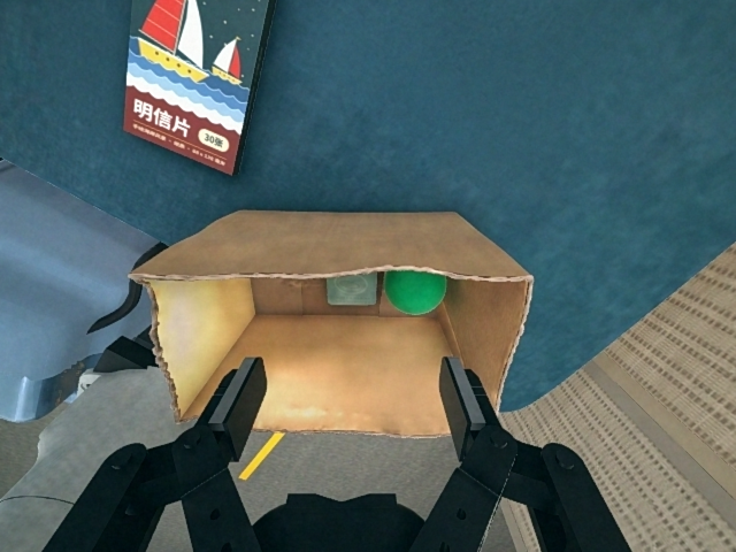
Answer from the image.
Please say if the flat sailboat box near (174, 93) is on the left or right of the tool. Left for the flat sailboat box near (174, 93).
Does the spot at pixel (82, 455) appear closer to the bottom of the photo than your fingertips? Yes.
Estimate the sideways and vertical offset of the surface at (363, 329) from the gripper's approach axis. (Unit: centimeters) You'd move 0.3 cm right and 9.4 cm down.
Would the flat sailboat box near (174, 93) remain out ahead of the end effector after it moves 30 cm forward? no
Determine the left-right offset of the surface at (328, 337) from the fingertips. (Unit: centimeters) About 3.6 cm left, I think.
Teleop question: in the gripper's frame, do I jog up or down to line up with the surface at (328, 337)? Shift down.
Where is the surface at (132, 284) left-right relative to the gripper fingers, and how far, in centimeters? It's 31.7 cm left.
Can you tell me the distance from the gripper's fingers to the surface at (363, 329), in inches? 7.2 in, roughly.
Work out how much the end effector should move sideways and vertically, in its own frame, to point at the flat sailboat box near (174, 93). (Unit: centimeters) It's 15.4 cm left and 13.5 cm up.
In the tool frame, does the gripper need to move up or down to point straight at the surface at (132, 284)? It's down in the gripper's frame.
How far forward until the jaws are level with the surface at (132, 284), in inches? It's 9.6 in.
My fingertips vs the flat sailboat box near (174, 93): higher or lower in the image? The fingertips are lower in the image.
